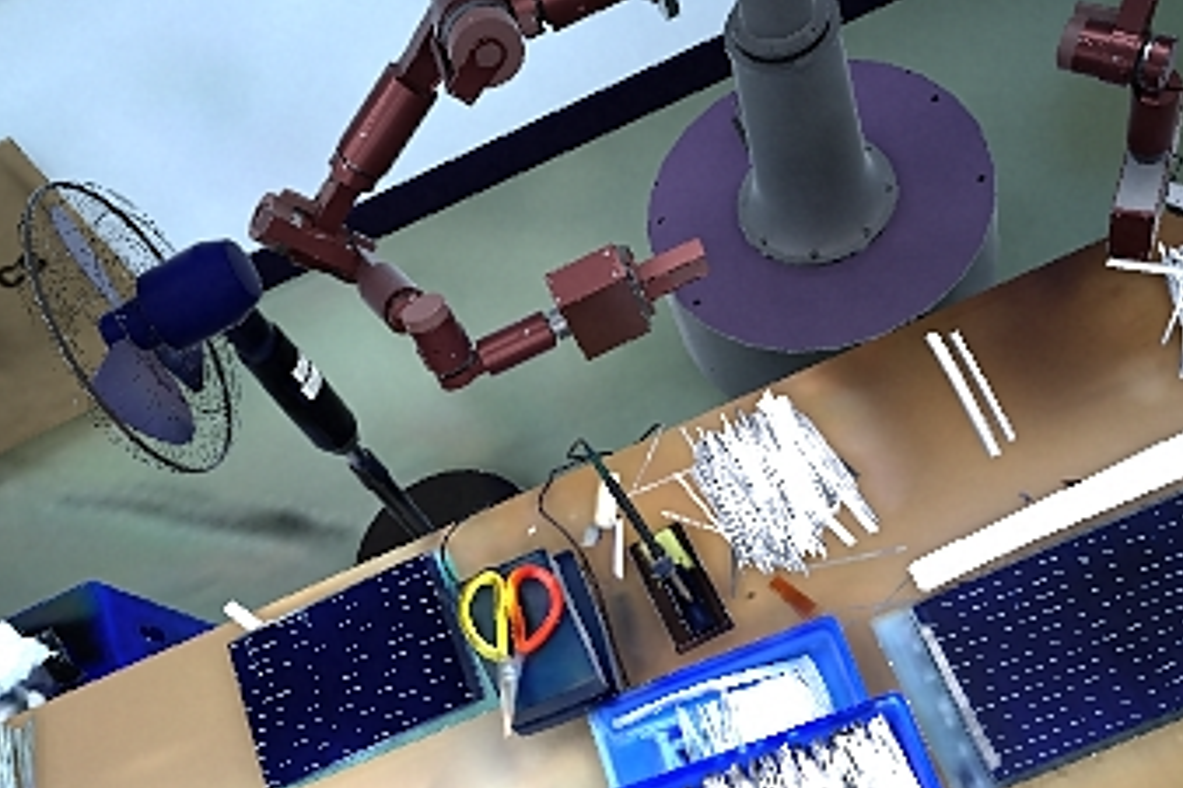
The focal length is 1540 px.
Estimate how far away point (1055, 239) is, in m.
2.681
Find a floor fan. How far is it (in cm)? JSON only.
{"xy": [201, 271], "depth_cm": 189.4}
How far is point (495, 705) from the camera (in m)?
1.835
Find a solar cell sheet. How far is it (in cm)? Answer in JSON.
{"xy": [1048, 688], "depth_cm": 163.1}
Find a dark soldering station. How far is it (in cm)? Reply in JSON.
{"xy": [554, 702], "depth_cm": 173.8}
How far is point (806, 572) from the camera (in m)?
1.785
